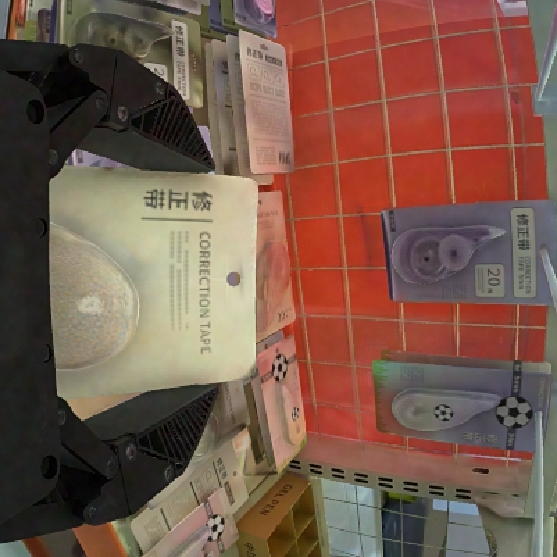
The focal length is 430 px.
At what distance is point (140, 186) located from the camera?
6.78 inches

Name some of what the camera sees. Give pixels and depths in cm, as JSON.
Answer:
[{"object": "soccer ball tape pack", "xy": [496, 400], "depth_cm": 31.1}, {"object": "purple tape pack", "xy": [471, 242], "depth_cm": 31.4}, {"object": "peg hook", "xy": [543, 103], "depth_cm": 27.9}]

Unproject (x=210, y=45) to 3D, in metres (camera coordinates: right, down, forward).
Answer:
(-0.080, -0.249, 0.412)

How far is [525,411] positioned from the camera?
30.5 centimetres

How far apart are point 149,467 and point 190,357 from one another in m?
0.063

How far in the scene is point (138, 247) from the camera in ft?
0.567

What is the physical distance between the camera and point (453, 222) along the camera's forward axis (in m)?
0.333

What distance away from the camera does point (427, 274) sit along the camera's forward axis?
0.342m

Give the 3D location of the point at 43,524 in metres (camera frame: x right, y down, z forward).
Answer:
(-0.063, 0.060, 0.086)

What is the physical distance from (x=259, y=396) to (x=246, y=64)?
14.33 inches

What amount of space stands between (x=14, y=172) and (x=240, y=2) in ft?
1.397

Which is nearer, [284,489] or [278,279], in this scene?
[278,279]

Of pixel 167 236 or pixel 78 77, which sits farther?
pixel 167 236

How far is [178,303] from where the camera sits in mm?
182

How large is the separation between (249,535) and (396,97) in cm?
52.5

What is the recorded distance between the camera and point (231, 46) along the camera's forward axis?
1.291 ft

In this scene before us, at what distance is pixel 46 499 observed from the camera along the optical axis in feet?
0.295

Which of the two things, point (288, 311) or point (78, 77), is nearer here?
point (78, 77)
